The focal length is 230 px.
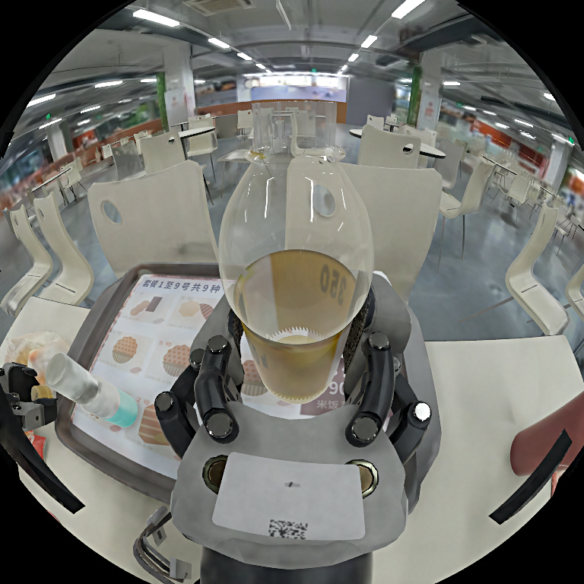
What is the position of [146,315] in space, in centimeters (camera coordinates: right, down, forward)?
(-19.4, 3.2, 26.4)

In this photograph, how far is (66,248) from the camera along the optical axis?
2.325 feet

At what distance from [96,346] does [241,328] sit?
0.267 meters

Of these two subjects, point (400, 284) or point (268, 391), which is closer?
point (268, 391)

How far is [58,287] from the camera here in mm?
750

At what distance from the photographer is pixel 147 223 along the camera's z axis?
454 mm

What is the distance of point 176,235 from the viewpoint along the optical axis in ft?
1.547

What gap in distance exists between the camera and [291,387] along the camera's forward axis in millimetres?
124

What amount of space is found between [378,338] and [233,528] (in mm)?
79

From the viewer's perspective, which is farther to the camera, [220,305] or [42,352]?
[42,352]

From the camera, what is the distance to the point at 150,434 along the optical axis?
6.51 inches

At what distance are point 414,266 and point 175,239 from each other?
1.956 feet

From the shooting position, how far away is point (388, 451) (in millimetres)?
55

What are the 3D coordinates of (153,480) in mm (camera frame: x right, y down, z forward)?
(-129, 176, 136)

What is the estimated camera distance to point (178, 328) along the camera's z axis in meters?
0.252

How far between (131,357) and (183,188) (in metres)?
0.339

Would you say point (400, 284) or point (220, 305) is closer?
point (220, 305)
